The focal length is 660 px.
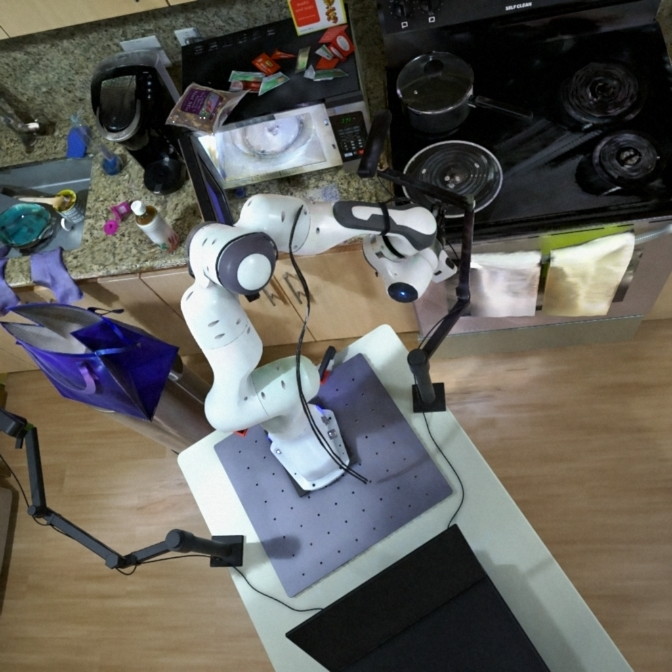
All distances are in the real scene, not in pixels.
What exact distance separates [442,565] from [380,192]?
101.3 cm

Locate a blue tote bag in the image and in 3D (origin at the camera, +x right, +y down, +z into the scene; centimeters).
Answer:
(89, 354), at (-61.9, 4.5, 165.4)

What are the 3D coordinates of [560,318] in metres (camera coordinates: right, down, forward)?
(0.745, -0.058, 2.182)

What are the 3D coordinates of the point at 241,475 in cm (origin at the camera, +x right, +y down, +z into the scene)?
(-24.7, 36.4, 171.7)

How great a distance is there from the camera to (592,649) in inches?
55.82

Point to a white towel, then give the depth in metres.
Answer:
[509,285], 1.793 metres

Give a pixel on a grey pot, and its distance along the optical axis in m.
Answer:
[464, 107], 1.749 m

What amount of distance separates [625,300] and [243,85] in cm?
131.5

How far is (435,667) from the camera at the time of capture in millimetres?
1382

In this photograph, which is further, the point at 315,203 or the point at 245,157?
the point at 245,157

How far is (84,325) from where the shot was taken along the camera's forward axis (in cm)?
201.9

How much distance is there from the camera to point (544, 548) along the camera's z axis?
151.2 cm

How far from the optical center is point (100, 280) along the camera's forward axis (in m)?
2.08

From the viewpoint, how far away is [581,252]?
165.5 centimetres

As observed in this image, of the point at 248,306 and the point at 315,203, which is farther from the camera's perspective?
the point at 248,306

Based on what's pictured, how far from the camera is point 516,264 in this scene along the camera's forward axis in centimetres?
169.7

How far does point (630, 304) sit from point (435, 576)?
47.37 inches

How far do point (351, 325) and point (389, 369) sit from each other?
695 mm

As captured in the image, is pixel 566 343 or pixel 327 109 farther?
pixel 566 343

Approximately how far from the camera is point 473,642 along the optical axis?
1384mm
